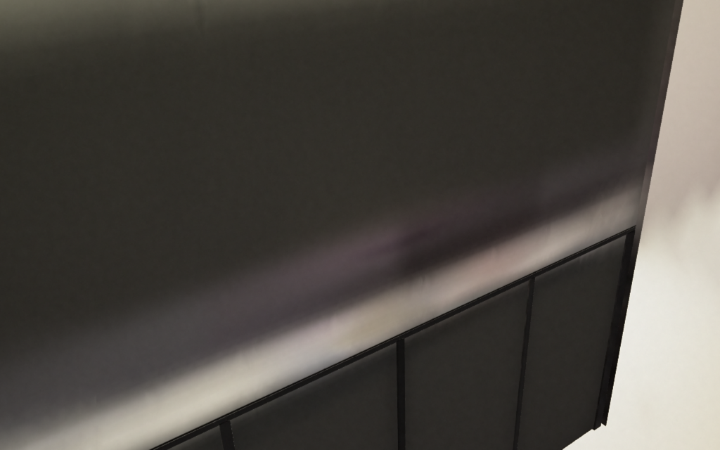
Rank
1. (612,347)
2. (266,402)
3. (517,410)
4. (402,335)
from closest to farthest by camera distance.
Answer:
1. (266,402)
2. (402,335)
3. (517,410)
4. (612,347)

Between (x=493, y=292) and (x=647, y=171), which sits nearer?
(x=493, y=292)

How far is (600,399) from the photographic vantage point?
2.978 m

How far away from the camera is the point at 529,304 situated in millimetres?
2350

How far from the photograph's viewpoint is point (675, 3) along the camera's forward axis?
7.281 ft

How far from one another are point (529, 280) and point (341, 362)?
2.709 ft

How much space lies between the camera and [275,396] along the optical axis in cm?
177.3

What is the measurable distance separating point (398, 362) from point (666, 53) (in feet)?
4.922

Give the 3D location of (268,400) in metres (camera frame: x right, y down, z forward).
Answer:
(-0.260, 0.497, 1.762)

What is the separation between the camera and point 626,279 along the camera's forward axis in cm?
271.3

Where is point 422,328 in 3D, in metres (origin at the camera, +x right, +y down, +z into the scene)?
(0.206, 0.338, 2.042)

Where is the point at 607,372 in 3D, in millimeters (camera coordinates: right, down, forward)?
(1160, 691, 2921)

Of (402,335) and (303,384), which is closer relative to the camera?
(303,384)

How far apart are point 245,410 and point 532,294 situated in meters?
1.170

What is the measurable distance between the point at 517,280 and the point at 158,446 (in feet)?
4.336

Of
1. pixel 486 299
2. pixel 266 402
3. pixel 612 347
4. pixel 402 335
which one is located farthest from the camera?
pixel 612 347

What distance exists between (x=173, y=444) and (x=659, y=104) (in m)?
2.071

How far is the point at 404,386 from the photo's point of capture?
209.2 cm

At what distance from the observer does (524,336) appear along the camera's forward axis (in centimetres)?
240.9

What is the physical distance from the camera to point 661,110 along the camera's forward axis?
237.3 cm

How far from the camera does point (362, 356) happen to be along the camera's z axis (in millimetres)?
1922

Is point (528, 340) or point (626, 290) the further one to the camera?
point (626, 290)

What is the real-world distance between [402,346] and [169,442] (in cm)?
76.5
